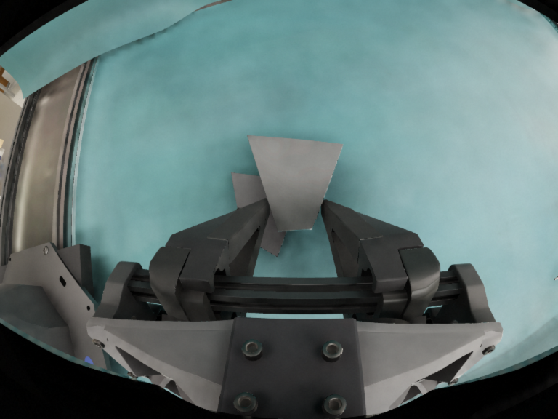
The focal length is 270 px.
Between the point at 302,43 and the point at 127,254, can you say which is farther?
the point at 302,43

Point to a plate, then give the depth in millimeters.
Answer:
(285, 167), 168 millimeters

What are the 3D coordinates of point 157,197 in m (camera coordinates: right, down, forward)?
(-0.104, -0.010, 0.209)

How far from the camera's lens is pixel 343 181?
0.20 meters

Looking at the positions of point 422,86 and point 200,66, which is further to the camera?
point 200,66

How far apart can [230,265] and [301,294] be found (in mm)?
59

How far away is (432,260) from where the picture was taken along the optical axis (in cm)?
8.2

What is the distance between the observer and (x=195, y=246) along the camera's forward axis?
0.10m

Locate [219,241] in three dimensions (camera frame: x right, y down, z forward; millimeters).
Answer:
(-22, 12, 97)

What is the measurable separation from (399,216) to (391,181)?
2.8 cm

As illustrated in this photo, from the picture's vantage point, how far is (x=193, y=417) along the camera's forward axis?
0.042 ft

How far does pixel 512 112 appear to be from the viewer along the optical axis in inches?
7.72

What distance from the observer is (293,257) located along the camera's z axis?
0.18 m

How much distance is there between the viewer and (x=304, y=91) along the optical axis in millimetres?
221

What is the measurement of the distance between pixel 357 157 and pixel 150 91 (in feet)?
0.73

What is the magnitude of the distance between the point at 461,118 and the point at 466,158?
44 millimetres

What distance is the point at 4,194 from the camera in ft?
0.73

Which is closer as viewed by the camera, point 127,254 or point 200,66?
point 127,254
